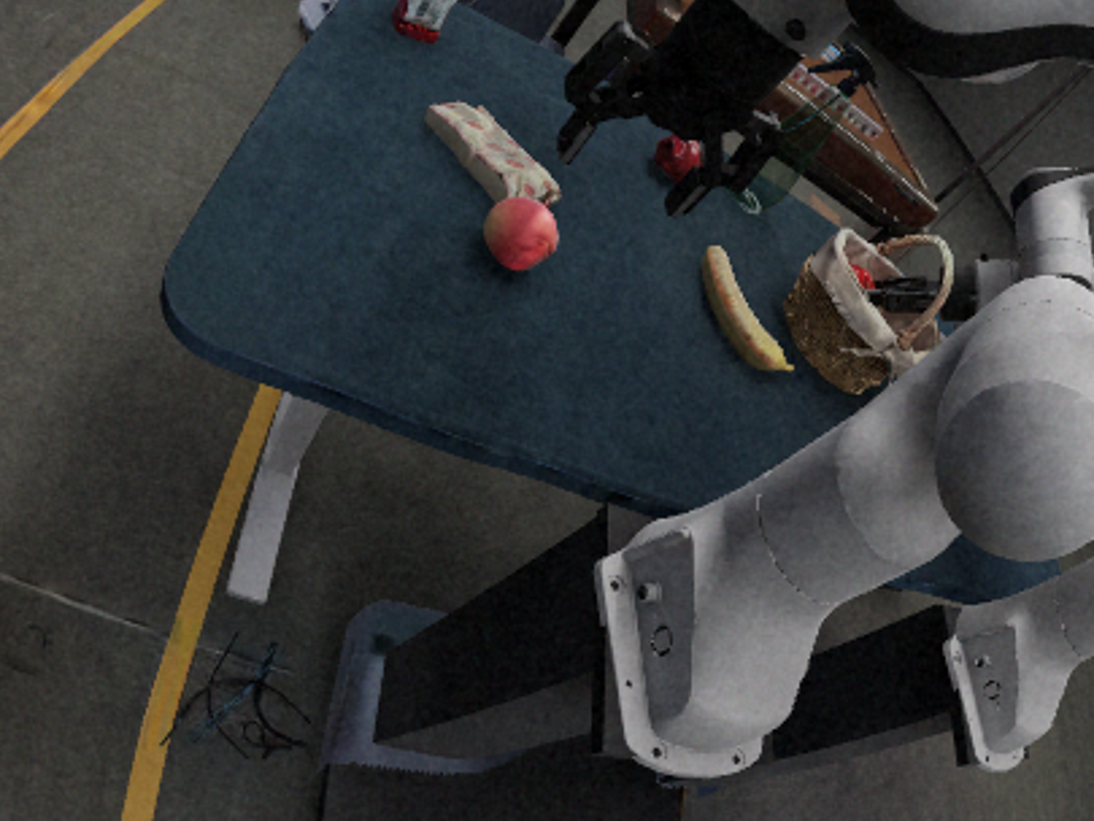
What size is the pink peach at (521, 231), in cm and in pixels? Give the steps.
Physical span ≈ 6.6 cm
Edges: (489, 250), (550, 214)
Apparent span = √((550 − 489)² + (250 − 214)²) = 71 px
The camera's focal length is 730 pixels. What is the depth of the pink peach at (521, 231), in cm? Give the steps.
Distance = focal length × physical span ÷ apparent span = 730 × 6.6 ÷ 71 = 67.9 cm
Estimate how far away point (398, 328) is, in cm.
58.8
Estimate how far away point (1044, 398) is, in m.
0.262
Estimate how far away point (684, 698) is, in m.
0.454
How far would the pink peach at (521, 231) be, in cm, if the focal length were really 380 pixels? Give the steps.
Distance = focal length × physical span ÷ apparent span = 380 × 6.6 ÷ 71 = 35.3 cm
